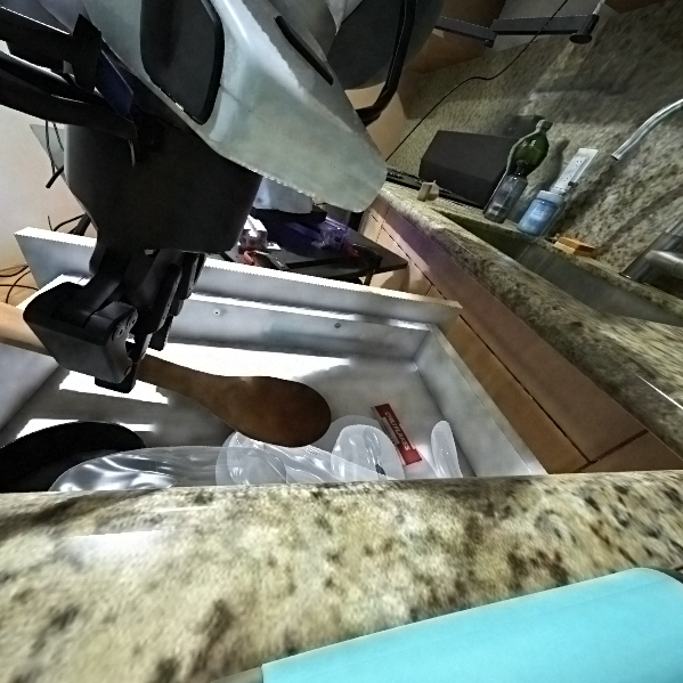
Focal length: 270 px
Who is nearer to the camera, the wooden spoon @ (257, 414) or the blue container @ (541, 212)? The wooden spoon
dist the blue container @ (541, 212) to the small dark bottle @ (518, 178)? About 0.126 meters
I'd like the distance from the camera to the point at (539, 114). About 1.034 meters
What's the straight distance from the point at (480, 430) over to the plastic cutlery @ (444, 437)? About 0.035 meters
Where along the depth axis is the red spice packet @ (407, 450), counting from the camera? About 0.255 meters
How much more depth does the point at (21, 282) have than the small dark bottle @ (518, 178)? About 0.422 meters
From this vantage point, how far off is the plastic cutlery @ (444, 437)? About 0.275 meters
Of the point at (37, 5) and the point at (537, 292), which lies nearer to the camera? The point at (37, 5)
